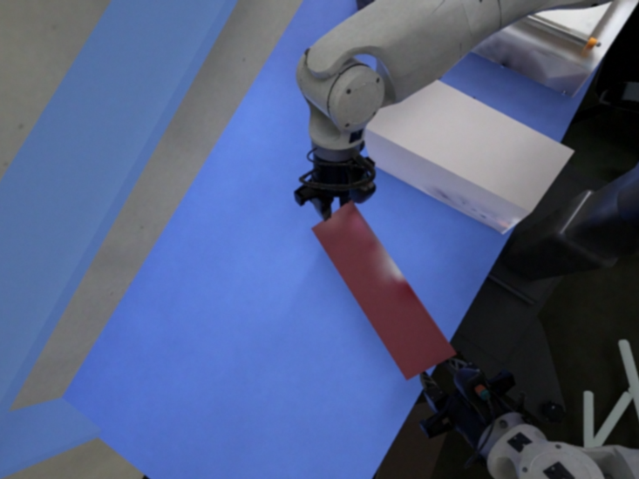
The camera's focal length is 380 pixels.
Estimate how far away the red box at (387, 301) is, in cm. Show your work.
Actual size ≈ 29.6 cm
Edge pixels: (331, 216), (431, 367)
Apparent size = √((431 − 331)² + (367 − 216)²) = 181 px
Distance = focal length × actual size ÷ apparent size = 380 × 29.6 ÷ 181 = 62.1 cm
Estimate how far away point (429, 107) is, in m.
0.587
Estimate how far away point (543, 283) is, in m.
1.191
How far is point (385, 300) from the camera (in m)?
0.617
